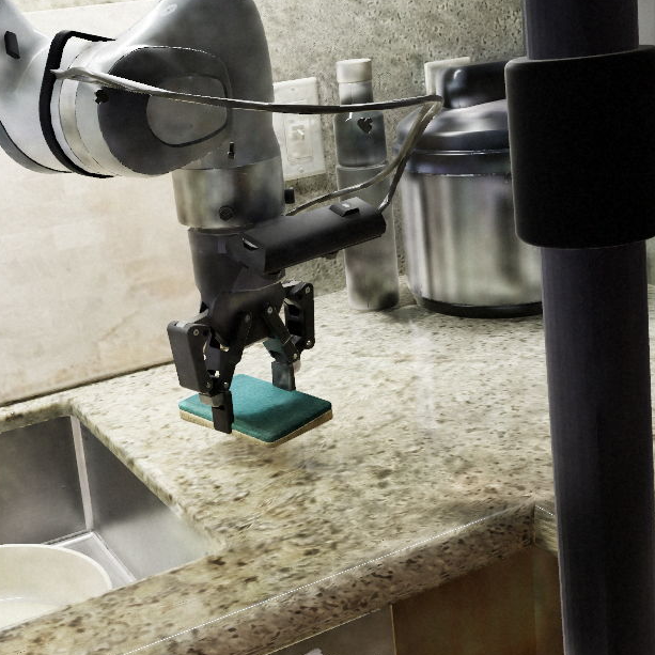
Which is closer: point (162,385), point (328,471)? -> That would be point (328,471).
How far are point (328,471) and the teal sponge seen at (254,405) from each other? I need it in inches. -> Roughly 3.4 in.
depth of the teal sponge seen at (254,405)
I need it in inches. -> Depth: 37.0 in.
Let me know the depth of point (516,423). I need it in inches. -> Estimated at 37.9 in.
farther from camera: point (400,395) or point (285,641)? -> The farther one is point (400,395).
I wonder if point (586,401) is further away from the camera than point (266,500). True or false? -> False.
